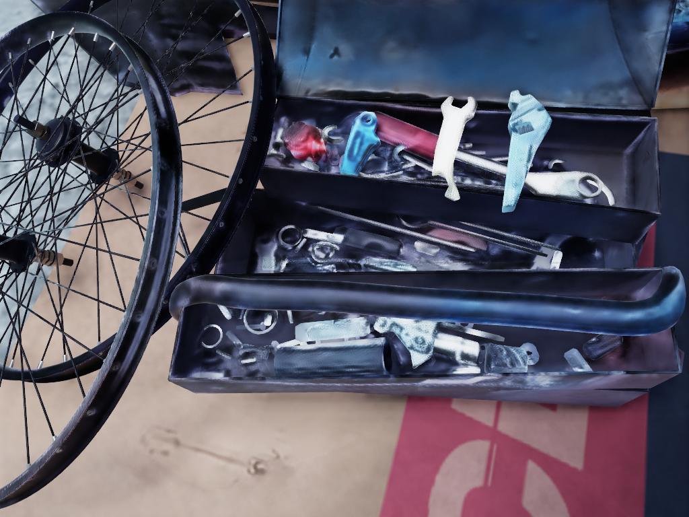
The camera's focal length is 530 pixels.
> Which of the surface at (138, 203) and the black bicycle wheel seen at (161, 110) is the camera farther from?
The surface at (138, 203).
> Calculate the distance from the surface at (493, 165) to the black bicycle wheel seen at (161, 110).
297 mm.
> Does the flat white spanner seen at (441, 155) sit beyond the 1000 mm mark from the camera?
No.
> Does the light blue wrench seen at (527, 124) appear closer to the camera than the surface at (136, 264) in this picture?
Yes.
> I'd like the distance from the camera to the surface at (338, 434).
523 mm.
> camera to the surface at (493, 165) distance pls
465 mm.
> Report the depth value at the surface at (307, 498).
503 mm.
